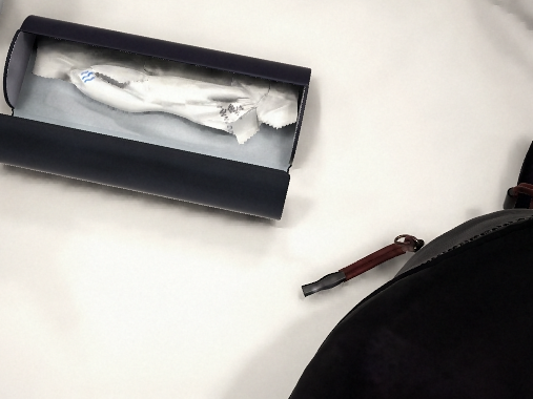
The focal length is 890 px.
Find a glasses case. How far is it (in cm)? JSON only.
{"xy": [206, 177], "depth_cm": 45.7}
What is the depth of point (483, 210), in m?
0.498
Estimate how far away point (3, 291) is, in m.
0.493
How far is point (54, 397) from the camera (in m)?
0.477
